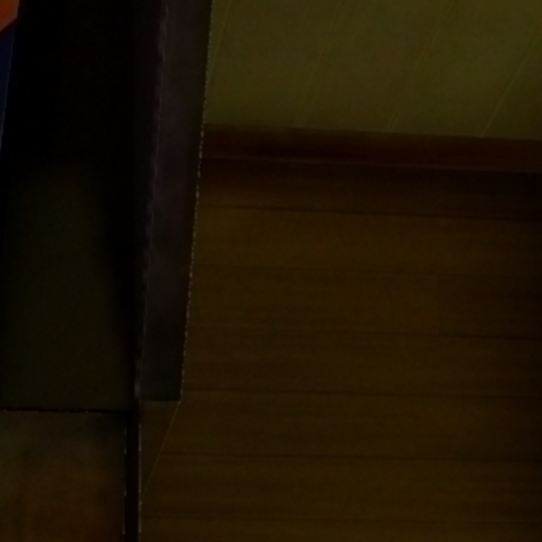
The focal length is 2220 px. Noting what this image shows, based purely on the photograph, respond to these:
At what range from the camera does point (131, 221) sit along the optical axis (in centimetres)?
105.9

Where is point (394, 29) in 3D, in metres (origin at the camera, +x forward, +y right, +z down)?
(1.810, 0.100, -0.195)

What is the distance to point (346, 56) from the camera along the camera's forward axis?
1.854 m

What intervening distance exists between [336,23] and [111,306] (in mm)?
799

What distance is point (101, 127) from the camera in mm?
1074

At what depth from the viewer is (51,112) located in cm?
107.3

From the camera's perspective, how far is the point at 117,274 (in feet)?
3.438

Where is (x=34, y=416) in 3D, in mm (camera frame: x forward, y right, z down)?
(1017, -108, 66)

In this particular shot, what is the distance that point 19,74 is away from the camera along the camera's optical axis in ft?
3.508

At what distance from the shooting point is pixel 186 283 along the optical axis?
0.989 metres

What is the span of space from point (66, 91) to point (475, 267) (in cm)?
94.9

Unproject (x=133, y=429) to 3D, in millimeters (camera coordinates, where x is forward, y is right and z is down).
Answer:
(1031, -64, 73)

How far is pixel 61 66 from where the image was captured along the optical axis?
108.3cm

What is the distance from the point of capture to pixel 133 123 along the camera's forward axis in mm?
1073
